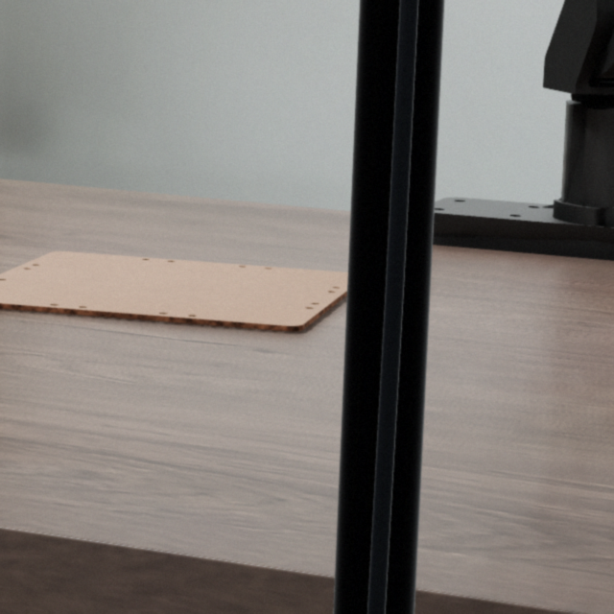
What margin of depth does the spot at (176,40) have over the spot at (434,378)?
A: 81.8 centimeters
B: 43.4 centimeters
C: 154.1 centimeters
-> A
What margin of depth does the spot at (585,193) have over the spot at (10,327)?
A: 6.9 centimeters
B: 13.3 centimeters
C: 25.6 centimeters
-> C
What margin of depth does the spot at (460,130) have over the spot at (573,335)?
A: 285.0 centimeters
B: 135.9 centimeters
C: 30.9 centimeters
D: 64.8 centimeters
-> D
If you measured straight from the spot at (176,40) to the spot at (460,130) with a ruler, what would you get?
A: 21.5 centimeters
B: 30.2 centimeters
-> A
